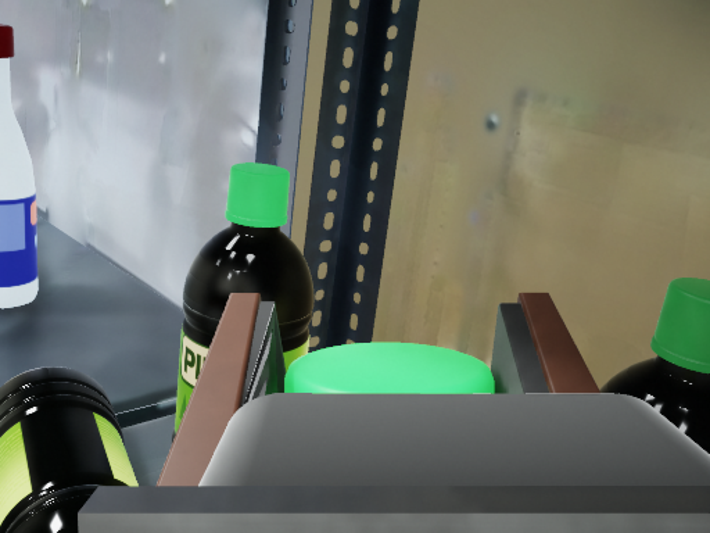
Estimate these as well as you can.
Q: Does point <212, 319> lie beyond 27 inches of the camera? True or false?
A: false
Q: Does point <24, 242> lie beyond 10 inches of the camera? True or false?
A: true
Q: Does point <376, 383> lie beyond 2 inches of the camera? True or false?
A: true
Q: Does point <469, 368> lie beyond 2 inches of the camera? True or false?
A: true
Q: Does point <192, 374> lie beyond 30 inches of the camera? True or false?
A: false
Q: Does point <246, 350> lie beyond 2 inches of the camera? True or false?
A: true
